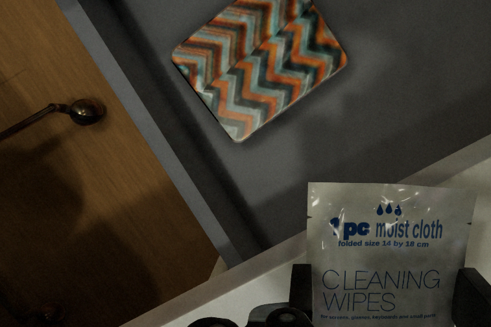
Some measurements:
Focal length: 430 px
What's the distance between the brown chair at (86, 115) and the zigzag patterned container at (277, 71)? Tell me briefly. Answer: roughly 69.4 cm
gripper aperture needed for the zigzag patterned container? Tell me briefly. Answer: Around 10.4 cm, I'd say.
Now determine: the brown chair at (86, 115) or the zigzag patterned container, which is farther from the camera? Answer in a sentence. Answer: The brown chair is the farther one.
